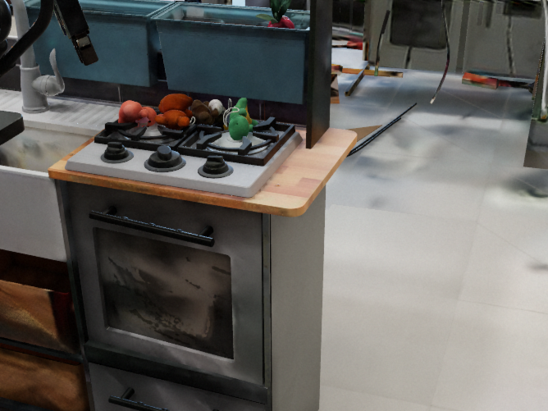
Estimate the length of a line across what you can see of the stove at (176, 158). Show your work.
Real size ~ 32.4 cm
Edges: (67, 160), (287, 157)
Size in pixels = sqrt((287 - 67)**2 + (160 - 157)**2) = 220 px
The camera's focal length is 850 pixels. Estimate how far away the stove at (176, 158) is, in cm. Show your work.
Distance from the camera = focal length * real size / size in pixels = 850 * 32.4 / 220 = 125.2 cm
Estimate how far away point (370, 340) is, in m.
1.845
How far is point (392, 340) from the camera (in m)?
1.845
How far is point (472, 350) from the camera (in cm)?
180.4
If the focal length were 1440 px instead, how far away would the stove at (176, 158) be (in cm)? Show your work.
Distance from the camera = focal length * real size / size in pixels = 1440 * 32.4 / 220 = 212.1 cm
